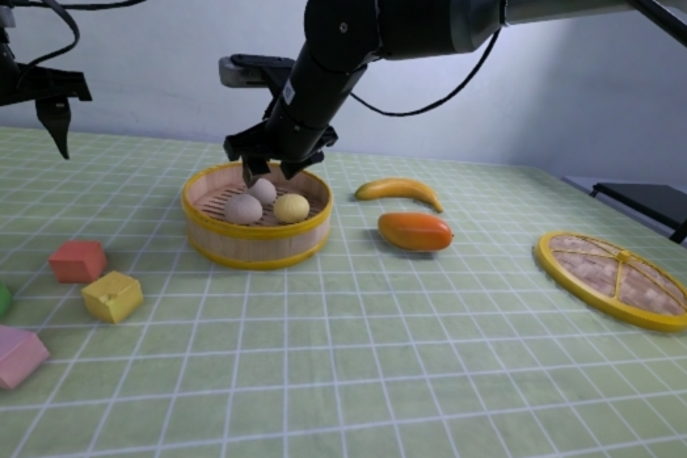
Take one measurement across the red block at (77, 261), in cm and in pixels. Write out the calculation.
True size ≈ 5.0 cm
Edge pixels: (77, 240), (77, 283)
Apparent size = 283 - 240 = 43 px
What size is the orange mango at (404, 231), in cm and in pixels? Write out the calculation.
True size ≈ 11.0 cm
Edge pixels: (379, 231), (450, 231)
Apparent size = 450 - 379 = 71 px
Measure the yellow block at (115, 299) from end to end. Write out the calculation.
True size ≈ 4.8 cm
Edge pixels: (101, 276), (125, 316)
Apparent size = sqrt((125 - 101)^2 + (316 - 276)^2) = 47 px
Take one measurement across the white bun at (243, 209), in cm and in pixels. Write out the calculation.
True size ≈ 5.1 cm
Edge pixels: (224, 209), (261, 209)
Apparent size = 261 - 224 = 37 px
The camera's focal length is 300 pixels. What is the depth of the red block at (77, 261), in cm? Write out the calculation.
Distance = focal length * true size / apparent size = 300 * 5.0 / 43 = 34.9 cm
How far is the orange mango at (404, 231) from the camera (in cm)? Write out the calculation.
Distance = focal length * true size / apparent size = 300 * 11.0 / 71 = 46.5 cm
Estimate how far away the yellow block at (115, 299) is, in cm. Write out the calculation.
Distance = focal length * true size / apparent size = 300 * 4.8 / 47 = 30.6 cm
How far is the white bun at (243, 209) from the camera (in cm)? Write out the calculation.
Distance = focal length * true size / apparent size = 300 * 5.1 / 37 = 41.4 cm
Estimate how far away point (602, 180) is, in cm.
105.5
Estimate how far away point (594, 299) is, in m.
0.428
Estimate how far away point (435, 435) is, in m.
0.260
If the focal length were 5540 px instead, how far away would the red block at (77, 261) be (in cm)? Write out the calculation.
Distance = focal length * true size / apparent size = 5540 * 5.0 / 43 = 644.2 cm
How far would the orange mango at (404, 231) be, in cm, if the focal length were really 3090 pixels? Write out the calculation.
Distance = focal length * true size / apparent size = 3090 * 11.0 / 71 = 478.7 cm
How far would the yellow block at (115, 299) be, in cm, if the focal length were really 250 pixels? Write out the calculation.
Distance = focal length * true size / apparent size = 250 * 4.8 / 47 = 25.5 cm
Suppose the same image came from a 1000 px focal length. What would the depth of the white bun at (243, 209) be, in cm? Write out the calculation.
Distance = focal length * true size / apparent size = 1000 * 5.1 / 37 = 137.8 cm
